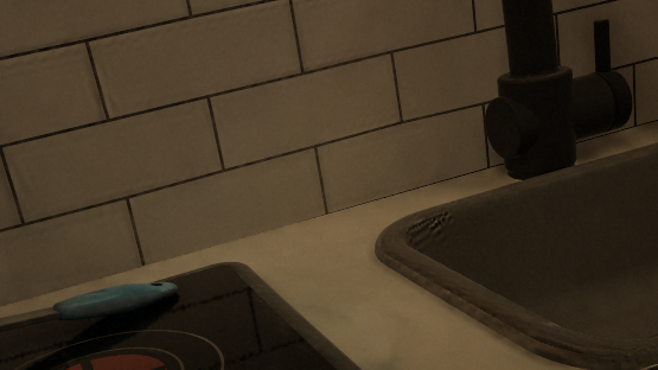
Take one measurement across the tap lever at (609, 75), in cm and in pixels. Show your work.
Actual size ~ 5.6 cm
Edge pixels: (597, 20), (621, 126)
Apparent size = sqrt((621 - 597)**2 + (126 - 20)**2) = 109 px
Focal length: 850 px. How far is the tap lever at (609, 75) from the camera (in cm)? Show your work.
Depth = focal length * actual size / apparent size = 850 * 5.6 / 109 = 43.7 cm
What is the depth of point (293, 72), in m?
0.421
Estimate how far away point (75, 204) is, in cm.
40.4
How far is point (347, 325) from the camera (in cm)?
31.7
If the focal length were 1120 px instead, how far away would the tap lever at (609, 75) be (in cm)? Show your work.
Depth = focal length * actual size / apparent size = 1120 * 5.6 / 109 = 57.5 cm
